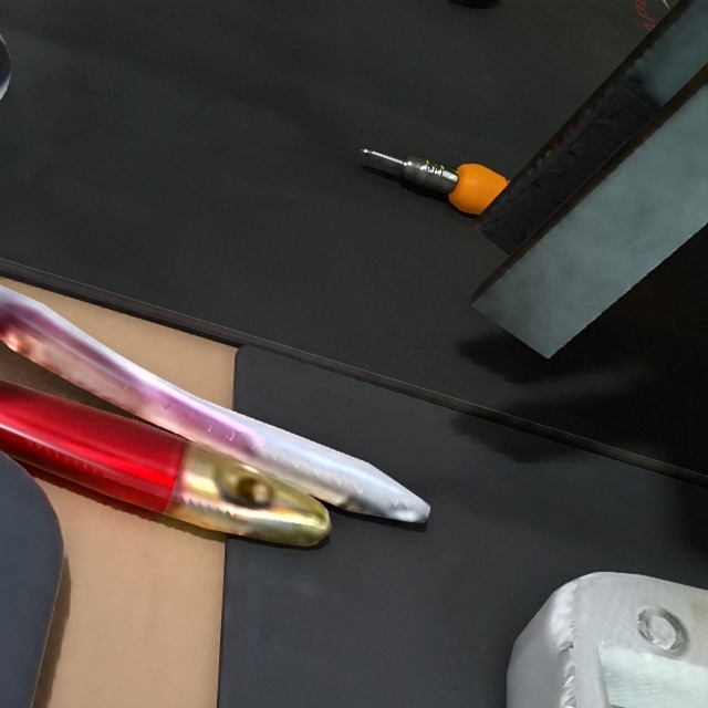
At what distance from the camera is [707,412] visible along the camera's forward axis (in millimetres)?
412

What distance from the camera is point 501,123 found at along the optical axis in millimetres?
510

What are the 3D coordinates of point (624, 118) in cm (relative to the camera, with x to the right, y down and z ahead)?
(6.2, -5.4, 29.5)

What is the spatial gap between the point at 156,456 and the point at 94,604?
1.43 inches

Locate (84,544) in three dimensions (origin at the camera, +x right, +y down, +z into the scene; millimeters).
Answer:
(-58, 41, 277)

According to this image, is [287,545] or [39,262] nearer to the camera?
[287,545]

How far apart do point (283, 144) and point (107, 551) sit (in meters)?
0.191

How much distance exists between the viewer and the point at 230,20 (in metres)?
0.482

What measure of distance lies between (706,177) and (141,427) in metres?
0.134

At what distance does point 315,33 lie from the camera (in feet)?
1.649

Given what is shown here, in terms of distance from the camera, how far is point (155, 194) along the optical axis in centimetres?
37.9

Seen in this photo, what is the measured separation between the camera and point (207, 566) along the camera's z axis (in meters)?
0.287

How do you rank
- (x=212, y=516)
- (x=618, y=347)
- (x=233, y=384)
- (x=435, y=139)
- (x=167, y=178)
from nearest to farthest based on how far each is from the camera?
(x=212, y=516) < (x=233, y=384) < (x=167, y=178) < (x=618, y=347) < (x=435, y=139)

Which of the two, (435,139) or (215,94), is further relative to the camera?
(435,139)

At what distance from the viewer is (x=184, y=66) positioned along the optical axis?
44.2 cm

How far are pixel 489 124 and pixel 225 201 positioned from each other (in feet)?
0.501

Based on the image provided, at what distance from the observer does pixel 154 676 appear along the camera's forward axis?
26.0 centimetres

